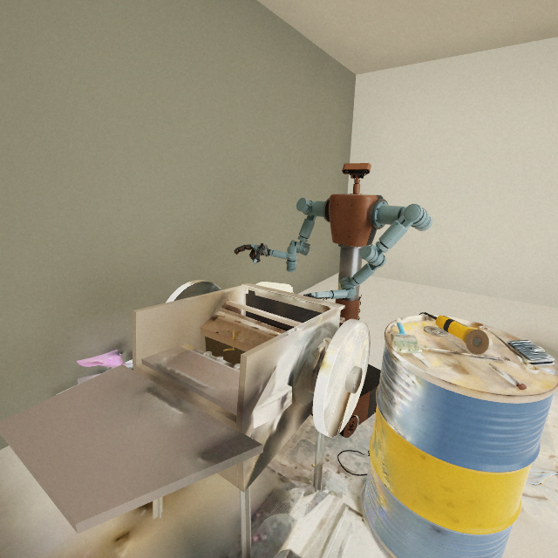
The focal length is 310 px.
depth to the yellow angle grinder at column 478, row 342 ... 125 cm
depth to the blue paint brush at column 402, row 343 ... 126 cm
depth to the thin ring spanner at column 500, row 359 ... 120 cm
